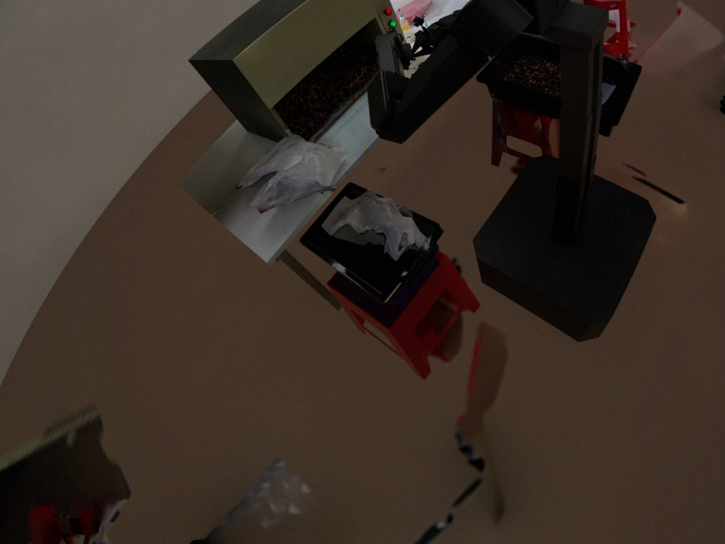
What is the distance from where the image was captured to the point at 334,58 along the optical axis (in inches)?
54.81

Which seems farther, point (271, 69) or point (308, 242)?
point (308, 242)

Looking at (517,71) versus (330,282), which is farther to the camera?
(517,71)

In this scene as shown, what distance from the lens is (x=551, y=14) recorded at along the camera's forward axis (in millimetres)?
587

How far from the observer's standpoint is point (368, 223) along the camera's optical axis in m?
1.115

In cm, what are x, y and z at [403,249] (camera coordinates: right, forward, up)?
(11.4, 104.2, 6.2)

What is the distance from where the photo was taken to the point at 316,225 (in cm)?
124.4

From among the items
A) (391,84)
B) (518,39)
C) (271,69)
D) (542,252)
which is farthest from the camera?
(518,39)

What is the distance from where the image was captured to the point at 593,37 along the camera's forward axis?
1.814ft

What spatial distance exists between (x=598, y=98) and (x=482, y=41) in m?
0.437

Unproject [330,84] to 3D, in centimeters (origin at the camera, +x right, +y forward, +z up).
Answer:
(-11.9, 133.0, 72.9)

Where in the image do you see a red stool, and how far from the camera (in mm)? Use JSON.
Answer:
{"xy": [390, 316], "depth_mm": 1146}

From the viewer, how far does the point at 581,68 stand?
2.093 ft

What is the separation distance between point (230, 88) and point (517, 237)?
3.847 ft

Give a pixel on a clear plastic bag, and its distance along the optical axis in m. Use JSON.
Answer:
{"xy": [297, 177], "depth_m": 1.049}

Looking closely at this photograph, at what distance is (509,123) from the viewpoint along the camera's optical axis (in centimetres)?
151.9

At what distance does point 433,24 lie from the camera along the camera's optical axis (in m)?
1.074

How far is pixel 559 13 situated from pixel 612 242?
0.876m

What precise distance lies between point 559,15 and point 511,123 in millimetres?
947
